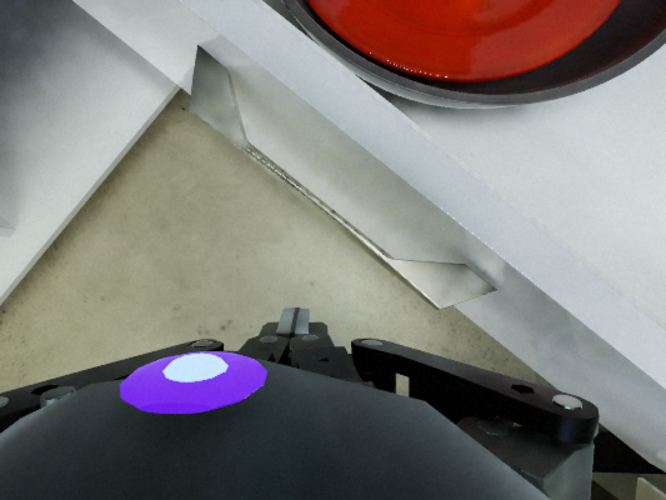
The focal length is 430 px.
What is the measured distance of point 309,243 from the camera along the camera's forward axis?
33.81 inches

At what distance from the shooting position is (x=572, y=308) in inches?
6.60

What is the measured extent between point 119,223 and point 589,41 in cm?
80.9

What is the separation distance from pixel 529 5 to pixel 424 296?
0.809 feet

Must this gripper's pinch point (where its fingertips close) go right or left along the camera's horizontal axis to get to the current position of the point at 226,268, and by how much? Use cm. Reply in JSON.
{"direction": "left", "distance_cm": 19.8}

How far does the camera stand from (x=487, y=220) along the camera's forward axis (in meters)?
0.17

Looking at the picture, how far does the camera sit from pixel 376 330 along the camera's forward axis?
860mm

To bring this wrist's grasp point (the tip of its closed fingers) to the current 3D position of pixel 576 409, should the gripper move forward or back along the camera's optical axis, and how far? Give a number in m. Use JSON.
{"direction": "back", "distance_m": 0.088}

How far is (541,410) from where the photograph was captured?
0.08 metres

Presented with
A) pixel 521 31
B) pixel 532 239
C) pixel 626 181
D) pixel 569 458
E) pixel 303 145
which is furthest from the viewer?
pixel 626 181

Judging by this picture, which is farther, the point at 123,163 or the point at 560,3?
the point at 123,163

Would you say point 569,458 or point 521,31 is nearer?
point 569,458

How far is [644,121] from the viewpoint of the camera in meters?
0.32

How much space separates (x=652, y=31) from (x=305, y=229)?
0.64 metres

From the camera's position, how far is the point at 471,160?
316 millimetres

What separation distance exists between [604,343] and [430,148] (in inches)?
4.00

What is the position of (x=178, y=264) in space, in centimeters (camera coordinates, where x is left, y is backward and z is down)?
(30.8, -84.3, 2.9)

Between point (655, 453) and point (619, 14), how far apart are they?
0.31 meters

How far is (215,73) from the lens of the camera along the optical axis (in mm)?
199

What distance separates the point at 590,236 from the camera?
0.32m

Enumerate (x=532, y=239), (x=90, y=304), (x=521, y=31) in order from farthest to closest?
(x=90, y=304)
(x=521, y=31)
(x=532, y=239)

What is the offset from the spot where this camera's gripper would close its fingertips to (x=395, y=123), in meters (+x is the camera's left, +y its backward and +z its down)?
(-0.038, 0.004, -0.081)

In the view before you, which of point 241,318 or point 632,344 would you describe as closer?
point 632,344

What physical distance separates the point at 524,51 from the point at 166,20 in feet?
0.75

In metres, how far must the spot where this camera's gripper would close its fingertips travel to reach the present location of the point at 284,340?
0.04

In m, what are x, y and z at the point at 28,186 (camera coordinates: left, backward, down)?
(0.515, -0.706, -0.107)

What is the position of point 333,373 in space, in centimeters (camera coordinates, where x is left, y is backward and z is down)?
(0.0, -9.0, 2.6)
